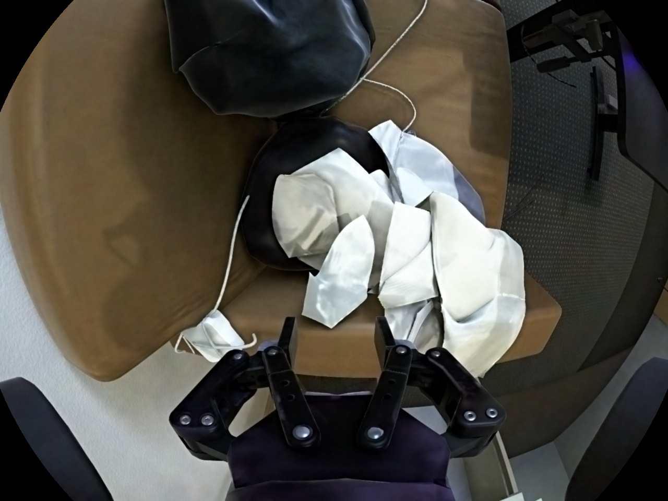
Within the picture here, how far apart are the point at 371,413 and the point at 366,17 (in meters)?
0.450

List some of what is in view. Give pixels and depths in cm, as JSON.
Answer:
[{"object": "white cable", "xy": [214, 309], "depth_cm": 28.6}]

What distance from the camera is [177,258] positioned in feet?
0.801

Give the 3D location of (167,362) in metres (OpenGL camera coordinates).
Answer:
(-0.365, -0.247, -0.423)

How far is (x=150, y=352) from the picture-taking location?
0.716 feet

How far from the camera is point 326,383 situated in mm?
1371

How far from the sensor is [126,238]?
18.3 centimetres

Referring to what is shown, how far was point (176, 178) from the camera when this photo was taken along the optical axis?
22.4 cm

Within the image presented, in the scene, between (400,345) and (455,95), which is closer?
(400,345)

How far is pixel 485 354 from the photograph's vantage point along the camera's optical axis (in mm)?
281

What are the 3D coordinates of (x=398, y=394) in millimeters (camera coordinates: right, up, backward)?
(26, -58, -87)

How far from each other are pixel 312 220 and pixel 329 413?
0.260 meters

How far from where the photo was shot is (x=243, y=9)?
121mm

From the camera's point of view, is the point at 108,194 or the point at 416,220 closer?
the point at 108,194

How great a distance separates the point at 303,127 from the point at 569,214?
1.333 metres

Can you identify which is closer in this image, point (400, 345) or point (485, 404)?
point (485, 404)

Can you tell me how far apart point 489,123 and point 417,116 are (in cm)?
15.8

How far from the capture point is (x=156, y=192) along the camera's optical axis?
0.673 feet
